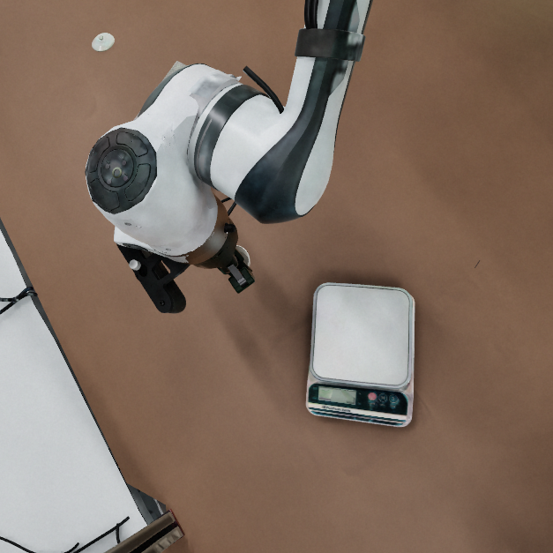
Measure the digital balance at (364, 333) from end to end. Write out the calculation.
True size ≈ 19.8 cm
Endpoints: (357, 421), (368, 285)
Size in the image = √((368 − 357)² + (421 − 285)²) = 136 px
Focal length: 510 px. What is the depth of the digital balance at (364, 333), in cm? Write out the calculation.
Depth = focal length × true size ÷ size in the image = 510 × 19.8 ÷ 136 = 74.2 cm
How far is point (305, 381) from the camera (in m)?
0.788
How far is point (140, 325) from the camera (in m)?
0.865
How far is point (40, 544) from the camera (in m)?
0.820
